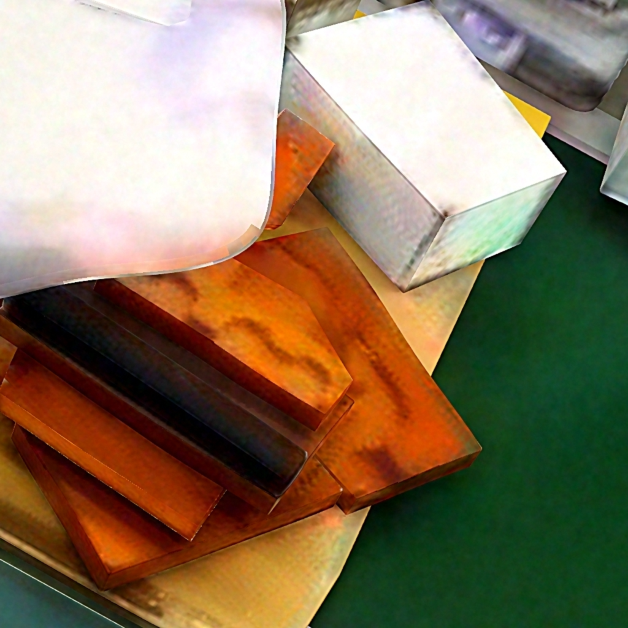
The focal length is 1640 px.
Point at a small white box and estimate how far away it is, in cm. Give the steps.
Position in the image: (455, 182)
Opposite edges: (316, 29), (496, 253)
Size in pixels = √((496 − 316)² + (253 − 29)²) = 287 px
Physical size ≈ 15.0 cm
Depth = focal length × physical size ÷ size in pixels = 1640 × 15.0 ÷ 287 = 85.7 cm
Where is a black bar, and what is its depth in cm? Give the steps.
Position in the image: (143, 378)
Opposite edges: (140, 401), (169, 358)
Size in pixels = √((169 − 140)² + (401 − 358)²) = 52 px
Physical size ≈ 2.1 cm
Depth = focal length × physical size ÷ size in pixels = 1640 × 2.1 ÷ 52 = 66.2 cm
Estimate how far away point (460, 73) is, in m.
0.87
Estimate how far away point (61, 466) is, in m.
0.68
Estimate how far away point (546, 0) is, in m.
0.95
